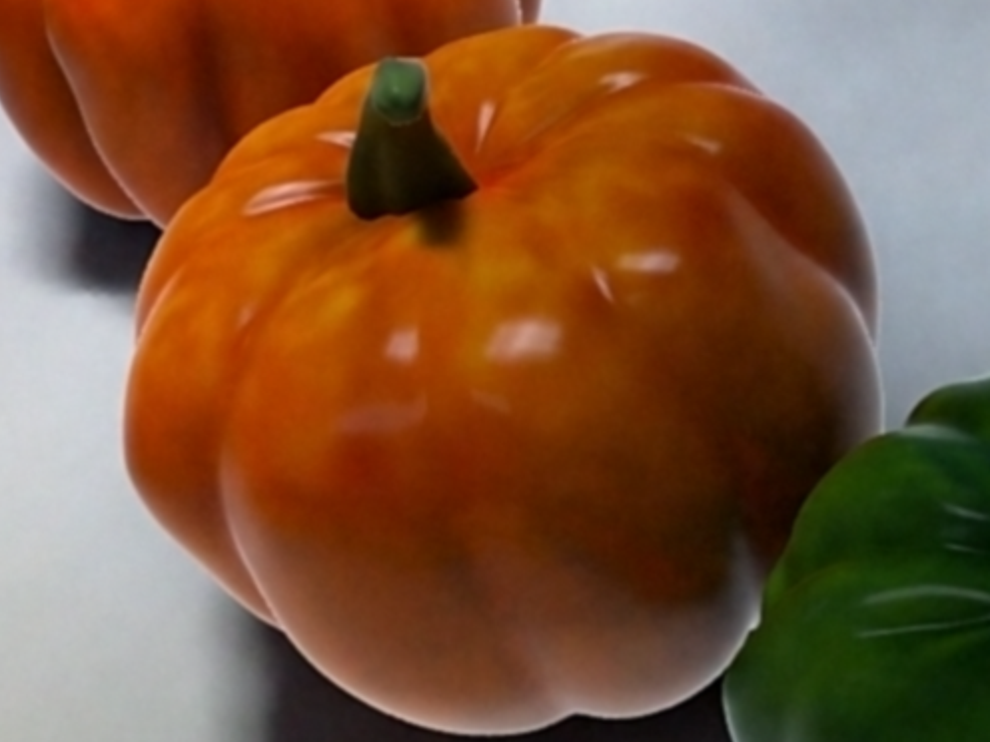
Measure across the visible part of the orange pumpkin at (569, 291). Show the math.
True size ≈ 7.4 cm
Edge pixels: (291, 642), (742, 74)
Size in pixels = √((742 − 291)² + (642 − 74)²) = 725 px
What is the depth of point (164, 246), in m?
0.195
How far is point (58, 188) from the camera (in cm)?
29.9
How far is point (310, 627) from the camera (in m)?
0.176
